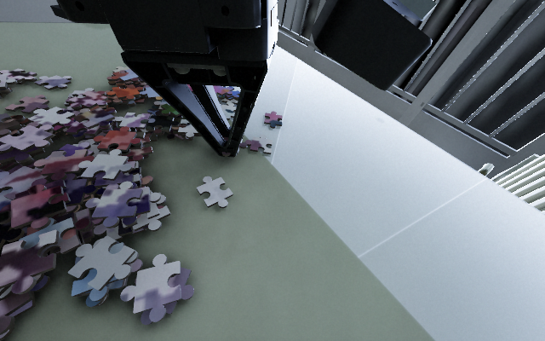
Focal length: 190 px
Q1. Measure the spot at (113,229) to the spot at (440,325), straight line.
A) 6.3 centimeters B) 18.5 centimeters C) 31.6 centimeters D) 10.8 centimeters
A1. B) 18.5 centimeters

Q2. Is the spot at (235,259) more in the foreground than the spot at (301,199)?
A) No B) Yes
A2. B) Yes

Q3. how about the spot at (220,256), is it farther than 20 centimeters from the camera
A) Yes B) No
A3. B) No

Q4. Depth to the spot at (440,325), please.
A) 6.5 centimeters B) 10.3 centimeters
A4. B) 10.3 centimeters

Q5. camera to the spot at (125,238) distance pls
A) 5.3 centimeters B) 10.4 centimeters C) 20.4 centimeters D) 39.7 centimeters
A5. B) 10.4 centimeters

